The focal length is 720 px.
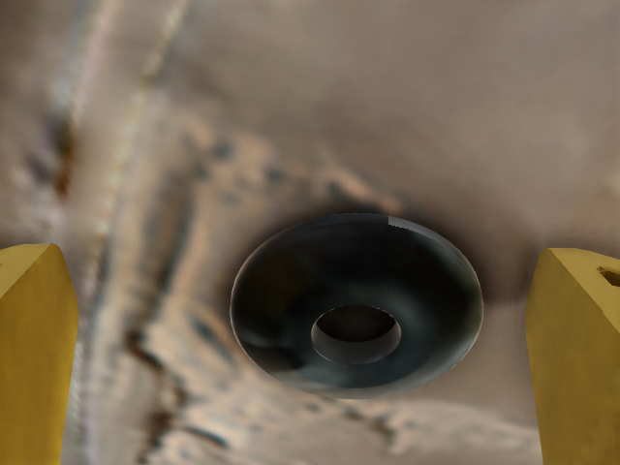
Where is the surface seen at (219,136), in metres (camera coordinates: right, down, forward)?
(-0.011, -0.012, 0.087)

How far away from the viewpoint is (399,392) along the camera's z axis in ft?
0.36

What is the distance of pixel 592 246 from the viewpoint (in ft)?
0.32

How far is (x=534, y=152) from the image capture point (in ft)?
0.29

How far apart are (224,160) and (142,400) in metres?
0.05

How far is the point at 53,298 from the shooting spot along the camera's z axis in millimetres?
93

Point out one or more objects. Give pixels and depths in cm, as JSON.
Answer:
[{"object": "black round washer", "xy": [377, 244], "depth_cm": 9.1}]

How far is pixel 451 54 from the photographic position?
0.259 feet

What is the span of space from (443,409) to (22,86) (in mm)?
81

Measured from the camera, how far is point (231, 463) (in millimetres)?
132

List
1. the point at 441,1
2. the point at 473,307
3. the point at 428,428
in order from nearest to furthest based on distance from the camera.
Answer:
the point at 441,1 < the point at 473,307 < the point at 428,428

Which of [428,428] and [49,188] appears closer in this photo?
[49,188]

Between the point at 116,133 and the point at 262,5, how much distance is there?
0.96 inches

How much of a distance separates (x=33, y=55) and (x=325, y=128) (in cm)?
3.4

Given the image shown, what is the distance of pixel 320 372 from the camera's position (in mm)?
105

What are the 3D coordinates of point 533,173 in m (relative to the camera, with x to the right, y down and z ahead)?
(0.028, -0.007, 0.089)

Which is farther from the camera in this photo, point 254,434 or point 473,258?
point 254,434

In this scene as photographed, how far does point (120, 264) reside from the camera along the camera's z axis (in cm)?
10.2
